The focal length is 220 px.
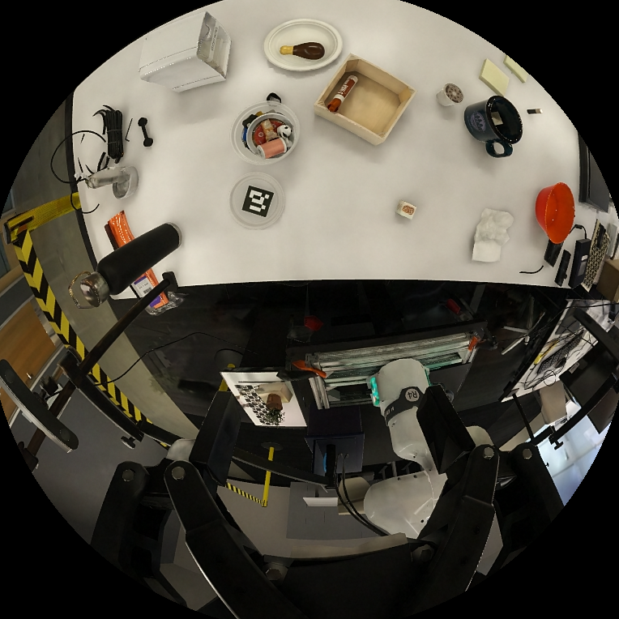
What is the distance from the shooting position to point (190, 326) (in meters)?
1.637

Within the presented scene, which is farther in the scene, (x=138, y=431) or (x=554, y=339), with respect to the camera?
(x=554, y=339)

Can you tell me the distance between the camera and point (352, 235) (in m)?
0.443

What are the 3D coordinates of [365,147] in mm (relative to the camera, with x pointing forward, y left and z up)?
(337, -108, 309)

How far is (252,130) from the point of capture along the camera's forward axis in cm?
27.9

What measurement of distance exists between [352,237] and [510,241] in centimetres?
45.5

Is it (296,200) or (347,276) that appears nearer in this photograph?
(296,200)

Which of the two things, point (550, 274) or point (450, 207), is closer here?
point (450, 207)

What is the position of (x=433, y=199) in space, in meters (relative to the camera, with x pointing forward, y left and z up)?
(0.382, -0.263, 0.233)

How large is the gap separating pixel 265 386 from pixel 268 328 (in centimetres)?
35.7

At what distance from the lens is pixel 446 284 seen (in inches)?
52.45

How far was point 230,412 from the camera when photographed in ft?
0.267

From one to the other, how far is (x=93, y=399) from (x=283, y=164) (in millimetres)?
569

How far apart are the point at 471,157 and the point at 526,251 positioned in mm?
336

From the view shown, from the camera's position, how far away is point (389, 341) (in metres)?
0.562

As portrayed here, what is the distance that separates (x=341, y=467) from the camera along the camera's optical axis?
31.10 inches

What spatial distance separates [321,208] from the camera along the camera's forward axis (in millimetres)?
414
